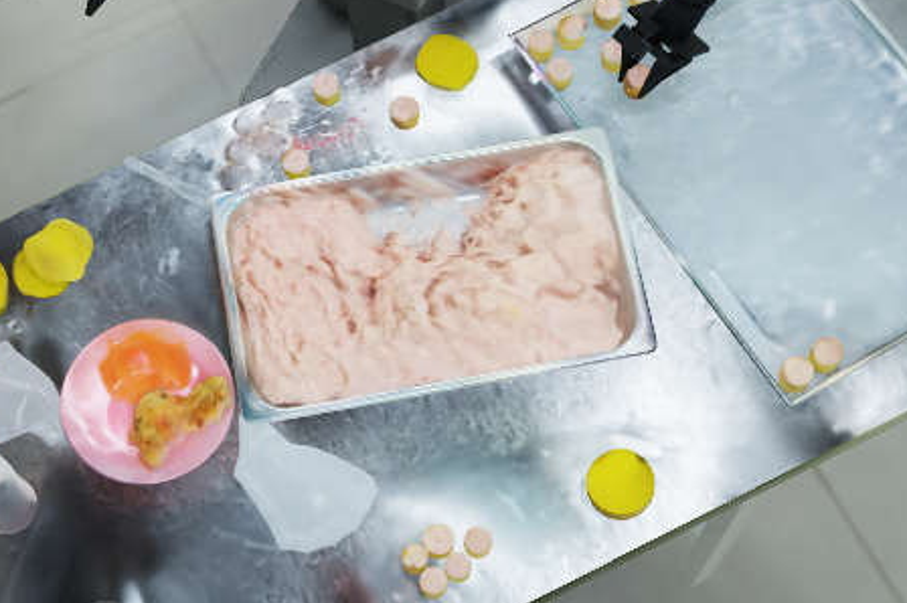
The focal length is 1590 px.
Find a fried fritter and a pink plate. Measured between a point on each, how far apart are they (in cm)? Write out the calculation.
Fried fritter: pixel (175, 411), depth: about 202.9 cm
Pink plate: pixel (177, 361), depth: about 206.8 cm
Difference in the image plane: about 6.8 cm
Depth difference = 206.8 - 202.9 = 3.9 cm
Total distance = sqrt(difference in the image plane^2 + depth difference^2) = sqrt(6.8^2 + 3.9^2) = 7.8 cm
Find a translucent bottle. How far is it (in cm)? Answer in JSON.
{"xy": [3, 514], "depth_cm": 195.4}
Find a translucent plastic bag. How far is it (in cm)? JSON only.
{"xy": [21, 389], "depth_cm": 201.3}
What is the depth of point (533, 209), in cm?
206.7
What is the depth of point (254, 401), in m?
1.989
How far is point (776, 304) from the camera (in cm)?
206.1
